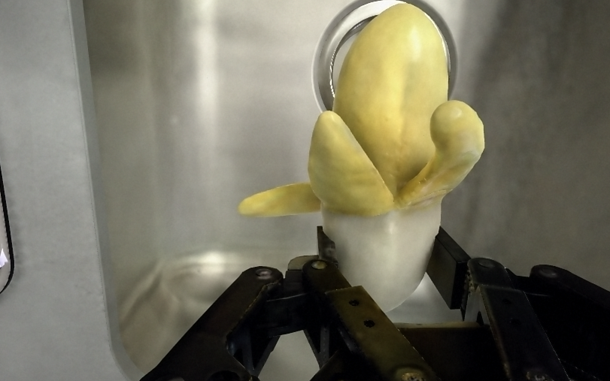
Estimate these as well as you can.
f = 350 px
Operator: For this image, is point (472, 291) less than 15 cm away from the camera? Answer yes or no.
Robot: yes
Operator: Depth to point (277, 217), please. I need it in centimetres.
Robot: 32.6 cm or so.
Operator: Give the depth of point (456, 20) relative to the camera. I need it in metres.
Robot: 0.283 m.
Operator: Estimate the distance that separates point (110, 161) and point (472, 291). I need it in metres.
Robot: Somewhere around 0.190 m.
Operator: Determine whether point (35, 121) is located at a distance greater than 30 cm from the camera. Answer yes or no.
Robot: no
